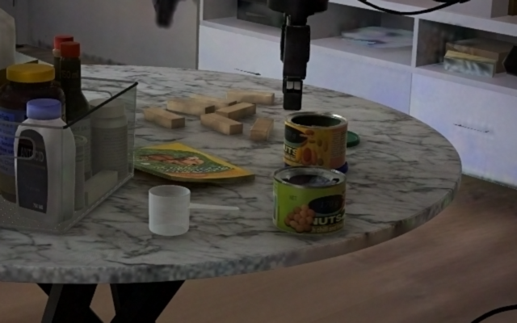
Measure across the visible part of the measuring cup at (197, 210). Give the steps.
Actual size ≈ 10.1 cm
Edge pixels: (148, 210), (238, 210)
Size in the image = 238 - 148 = 90 px
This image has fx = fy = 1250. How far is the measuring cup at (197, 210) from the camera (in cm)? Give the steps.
Depth = focal length × actual size / size in the image = 1250 × 10.1 / 90 = 140.3 cm
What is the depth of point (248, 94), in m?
2.05
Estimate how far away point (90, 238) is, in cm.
139.7
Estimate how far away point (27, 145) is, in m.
1.41
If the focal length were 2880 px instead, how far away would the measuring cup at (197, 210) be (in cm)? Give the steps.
Depth = focal length × actual size / size in the image = 2880 × 10.1 / 90 = 323.2 cm
